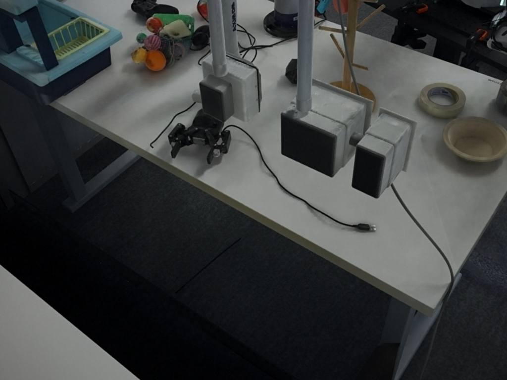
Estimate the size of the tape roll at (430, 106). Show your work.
Actual span ~ 11.5 cm
Edge pixels: (419, 94), (464, 105)
Span in pixels = sqrt((464 - 419)**2 + (105 - 94)**2) = 46 px
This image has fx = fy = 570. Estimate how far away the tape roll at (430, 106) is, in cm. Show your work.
Depth = focal length * actual span / span in pixels = 570 * 11.5 / 46 = 142.5 cm
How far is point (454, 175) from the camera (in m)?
1.331
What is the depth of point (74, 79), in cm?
161.5
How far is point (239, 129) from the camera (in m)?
1.477
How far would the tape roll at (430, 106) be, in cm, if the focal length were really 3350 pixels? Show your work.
Depth = focal length * actual span / span in pixels = 3350 * 11.5 / 46 = 837.5 cm
